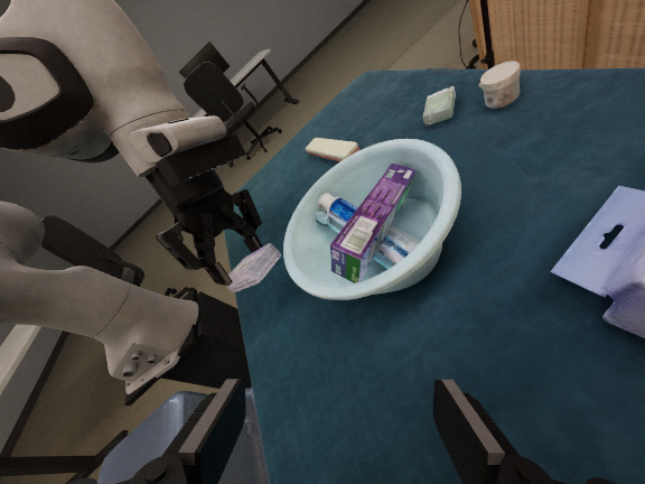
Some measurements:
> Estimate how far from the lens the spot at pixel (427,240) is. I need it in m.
0.244 m.
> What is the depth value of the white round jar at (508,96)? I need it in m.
0.388 m.
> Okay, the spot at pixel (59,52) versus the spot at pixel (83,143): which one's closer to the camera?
The spot at pixel (59,52).
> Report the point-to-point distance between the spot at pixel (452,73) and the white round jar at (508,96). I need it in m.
0.208 m.
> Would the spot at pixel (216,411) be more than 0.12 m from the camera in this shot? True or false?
False.
